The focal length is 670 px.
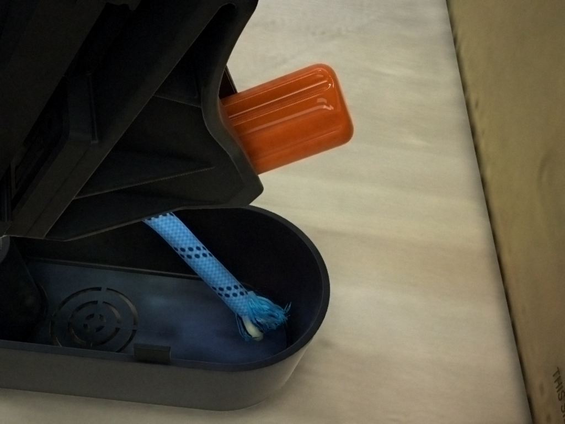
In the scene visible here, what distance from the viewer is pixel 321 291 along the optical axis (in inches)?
12.59

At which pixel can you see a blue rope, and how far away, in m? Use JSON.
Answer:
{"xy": [254, 311], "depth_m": 0.337}

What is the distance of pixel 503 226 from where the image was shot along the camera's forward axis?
0.420m

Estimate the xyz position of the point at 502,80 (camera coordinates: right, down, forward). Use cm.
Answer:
(14.9, -8.9, 45.1)

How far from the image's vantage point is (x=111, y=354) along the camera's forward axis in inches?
11.12

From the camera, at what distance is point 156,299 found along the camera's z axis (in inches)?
14.43

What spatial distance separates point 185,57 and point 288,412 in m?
0.231

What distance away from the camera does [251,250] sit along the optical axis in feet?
1.192

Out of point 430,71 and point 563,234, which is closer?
point 563,234

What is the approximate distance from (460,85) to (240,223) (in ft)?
0.895

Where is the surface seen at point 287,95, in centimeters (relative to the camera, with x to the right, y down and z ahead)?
(0.2, -3.7, 21.3)

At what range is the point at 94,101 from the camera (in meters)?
0.152

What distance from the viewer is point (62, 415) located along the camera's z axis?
322 mm

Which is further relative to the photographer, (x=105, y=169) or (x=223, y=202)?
(x=223, y=202)

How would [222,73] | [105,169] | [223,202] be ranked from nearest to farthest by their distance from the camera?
[222,73], [105,169], [223,202]

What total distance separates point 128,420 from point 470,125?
12.91 inches

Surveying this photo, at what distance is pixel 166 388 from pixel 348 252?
0.152m

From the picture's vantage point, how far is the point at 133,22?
141 millimetres
